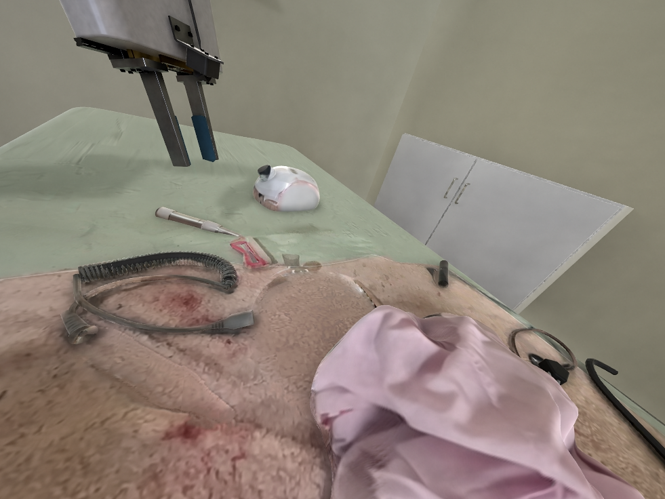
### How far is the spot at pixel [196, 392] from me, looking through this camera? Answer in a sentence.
Looking through the camera, the spot at pixel [196, 392] is about 165 mm away.

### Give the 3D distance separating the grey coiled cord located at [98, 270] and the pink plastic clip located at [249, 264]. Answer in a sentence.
The pink plastic clip located at [249, 264] lies at a distance from the grey coiled cord located at [98, 270] of about 140 mm.

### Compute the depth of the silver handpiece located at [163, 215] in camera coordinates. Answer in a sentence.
The silver handpiece located at [163, 215] has a depth from the camera of 327 mm.

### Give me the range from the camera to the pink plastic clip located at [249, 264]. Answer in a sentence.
The pink plastic clip located at [249, 264] lies at roughly 287 mm from the camera.

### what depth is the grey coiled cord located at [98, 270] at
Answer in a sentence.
Relative to the camera, the grey coiled cord located at [98, 270] sits at a depth of 209 mm.

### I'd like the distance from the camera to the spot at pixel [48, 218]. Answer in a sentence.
The camera depth at the spot at pixel [48, 218] is 266 mm.

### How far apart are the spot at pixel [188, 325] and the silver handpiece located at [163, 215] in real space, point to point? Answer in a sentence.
Measured in 3D, the distance from the spot at pixel [188, 325] to the silver handpiece located at [163, 215] is 214 mm.

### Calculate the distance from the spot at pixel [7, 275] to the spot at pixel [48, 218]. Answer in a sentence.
The straight-line distance between the spot at pixel [7, 275] and the spot at pixel [48, 218] is 107 mm.

